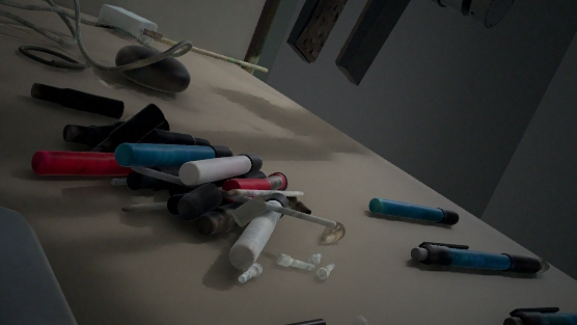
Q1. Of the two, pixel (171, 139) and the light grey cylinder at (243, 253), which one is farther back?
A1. Pixel (171, 139)

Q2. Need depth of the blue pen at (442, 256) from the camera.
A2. 0.326m

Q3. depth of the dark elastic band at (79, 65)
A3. 0.427m

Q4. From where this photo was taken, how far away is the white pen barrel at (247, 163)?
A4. 0.304m

